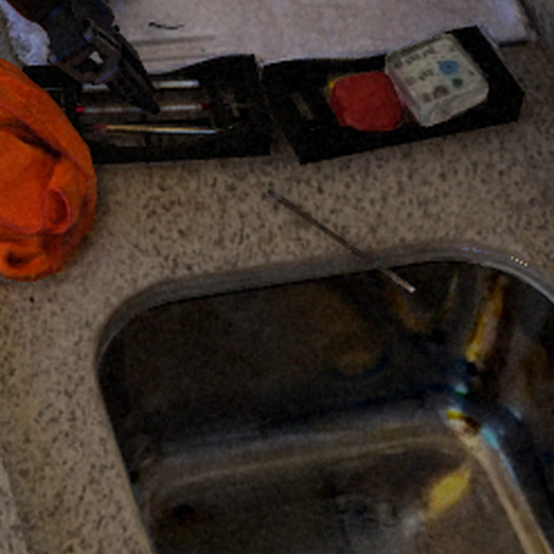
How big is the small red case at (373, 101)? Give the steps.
Real span ≈ 4.9 cm
Endpoints: (333, 110), (398, 97)
Apparent span = sqrt((398 - 333)^2 + (110 - 97)^2) = 66 px
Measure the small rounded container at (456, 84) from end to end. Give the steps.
Real span ≈ 6.2 cm
Endpoints: (398, 93), (477, 64)
Apparent span = sqrt((477 - 398)^2 + (93 - 64)^2) = 84 px
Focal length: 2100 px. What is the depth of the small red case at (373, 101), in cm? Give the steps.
Depth = focal length * real span / apparent span = 2100 * 4.9 / 66 = 155.9 cm
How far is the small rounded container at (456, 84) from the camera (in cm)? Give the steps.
Depth = focal length * real span / apparent span = 2100 * 6.2 / 84 = 155.0 cm
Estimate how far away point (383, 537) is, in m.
1.539
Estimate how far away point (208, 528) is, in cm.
154.0
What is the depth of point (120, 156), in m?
1.541
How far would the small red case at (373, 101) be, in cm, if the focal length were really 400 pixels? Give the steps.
Depth = focal length * real span / apparent span = 400 * 4.9 / 66 = 29.7 cm
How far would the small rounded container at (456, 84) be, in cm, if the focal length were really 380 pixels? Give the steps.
Depth = focal length * real span / apparent span = 380 * 6.2 / 84 = 28.0 cm
